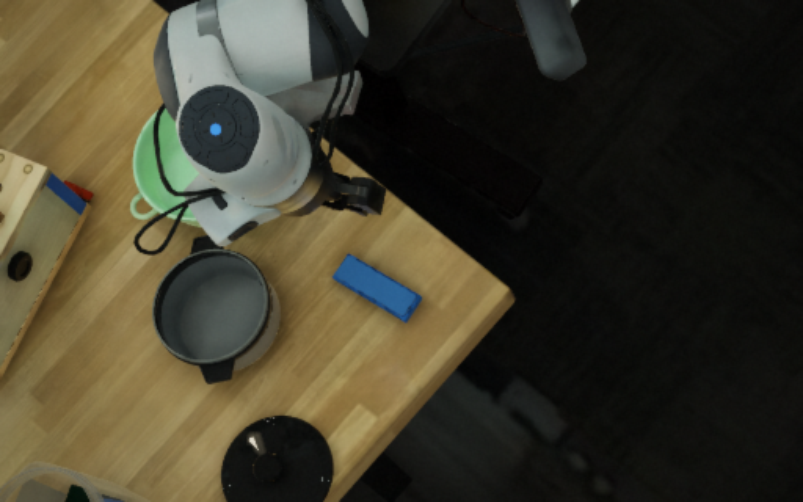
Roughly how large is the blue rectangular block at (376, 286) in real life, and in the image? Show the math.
True span ≈ 9.6 cm
Edges: (340, 265), (415, 310)
Span in the image = sqrt((415 - 340)^2 + (310 - 265)^2) = 87 px
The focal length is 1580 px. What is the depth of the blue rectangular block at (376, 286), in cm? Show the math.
Distance = focal length * true span / span in the image = 1580 * 9.6 / 87 = 174.3 cm
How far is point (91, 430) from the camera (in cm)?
169.2
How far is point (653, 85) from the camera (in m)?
2.511
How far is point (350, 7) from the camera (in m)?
1.327
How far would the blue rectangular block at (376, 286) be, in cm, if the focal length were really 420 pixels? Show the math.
Distance = focal length * true span / span in the image = 420 * 9.6 / 87 = 46.3 cm
